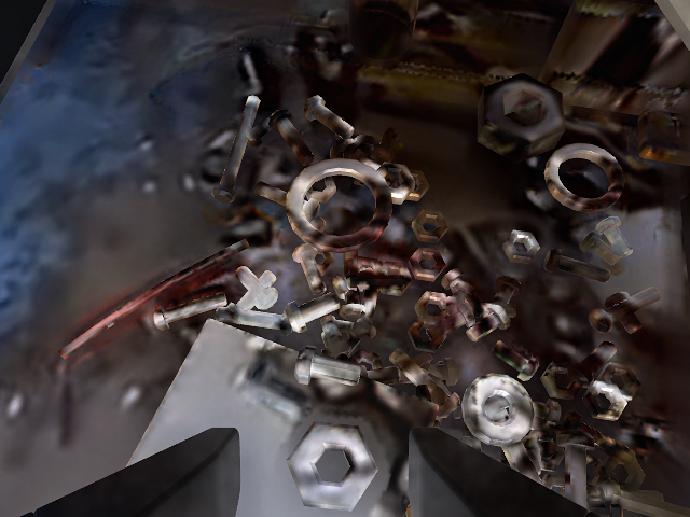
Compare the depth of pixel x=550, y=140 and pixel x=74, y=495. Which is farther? Pixel x=550, y=140.
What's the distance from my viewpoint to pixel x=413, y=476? 3.1 inches.
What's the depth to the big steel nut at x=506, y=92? 5.2 inches.
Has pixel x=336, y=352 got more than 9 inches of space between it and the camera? No.
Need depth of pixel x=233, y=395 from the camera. 4.0 inches.
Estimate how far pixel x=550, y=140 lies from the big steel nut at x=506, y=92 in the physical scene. 0.6 inches.
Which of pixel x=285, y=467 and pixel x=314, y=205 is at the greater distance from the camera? Pixel x=314, y=205.
